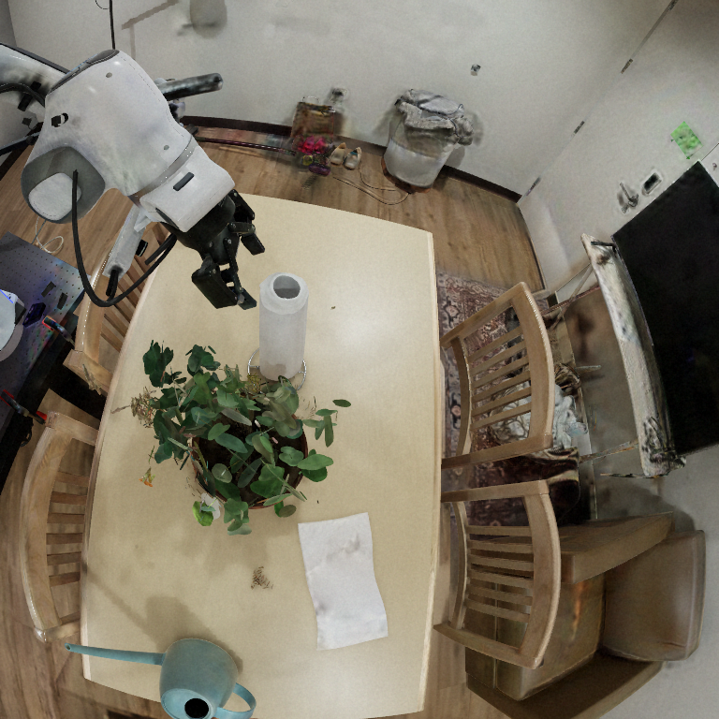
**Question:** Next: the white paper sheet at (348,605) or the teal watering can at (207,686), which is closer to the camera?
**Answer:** teal watering can

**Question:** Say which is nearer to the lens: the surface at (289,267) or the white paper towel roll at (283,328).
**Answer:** white paper towel roll at (283,328)

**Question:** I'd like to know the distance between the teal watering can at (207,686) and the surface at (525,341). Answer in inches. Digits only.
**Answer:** 41.6

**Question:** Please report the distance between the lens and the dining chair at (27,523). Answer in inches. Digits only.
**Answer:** 15.2

